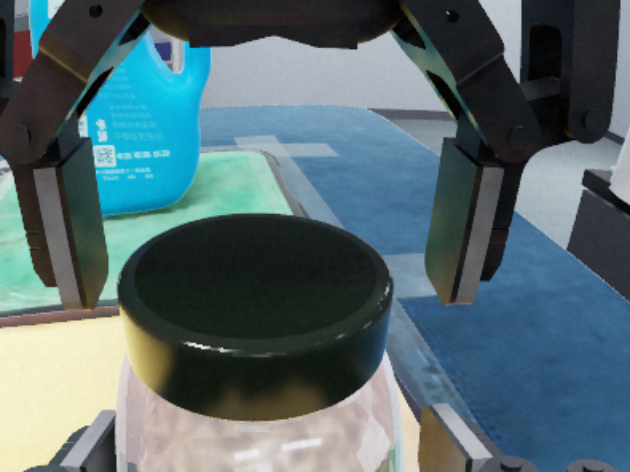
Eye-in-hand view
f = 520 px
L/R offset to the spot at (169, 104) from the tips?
Left: 2.9 in.

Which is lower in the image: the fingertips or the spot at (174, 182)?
The fingertips.

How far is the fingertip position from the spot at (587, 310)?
9.9 in.

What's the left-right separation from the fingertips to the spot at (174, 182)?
Left: 2.9 in.

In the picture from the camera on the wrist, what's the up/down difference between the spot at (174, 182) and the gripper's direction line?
Up: 3.3 in.

